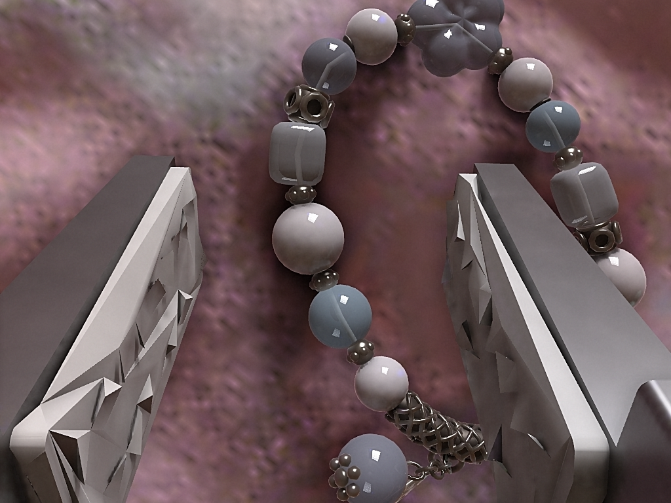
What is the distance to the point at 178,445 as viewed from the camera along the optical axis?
0.090 meters

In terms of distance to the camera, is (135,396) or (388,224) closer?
(135,396)

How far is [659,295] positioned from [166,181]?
0.241 ft

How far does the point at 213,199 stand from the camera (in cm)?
8.7

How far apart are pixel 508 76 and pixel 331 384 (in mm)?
51

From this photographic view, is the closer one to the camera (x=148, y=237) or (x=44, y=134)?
(x=148, y=237)

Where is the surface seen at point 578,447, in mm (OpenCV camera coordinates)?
(14, 11, 34)

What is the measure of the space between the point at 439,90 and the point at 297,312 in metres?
0.038

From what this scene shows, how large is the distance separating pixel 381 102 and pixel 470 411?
48mm

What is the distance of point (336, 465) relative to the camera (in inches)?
3.01

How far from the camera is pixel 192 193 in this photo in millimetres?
64

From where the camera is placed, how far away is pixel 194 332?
8.9cm

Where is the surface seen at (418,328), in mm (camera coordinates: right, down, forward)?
(12, 11, 90)

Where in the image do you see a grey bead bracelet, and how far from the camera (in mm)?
[321,236], 80 mm

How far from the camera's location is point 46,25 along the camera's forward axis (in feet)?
0.284

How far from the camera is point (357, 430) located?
9.1 centimetres

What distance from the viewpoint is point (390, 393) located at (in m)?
0.081
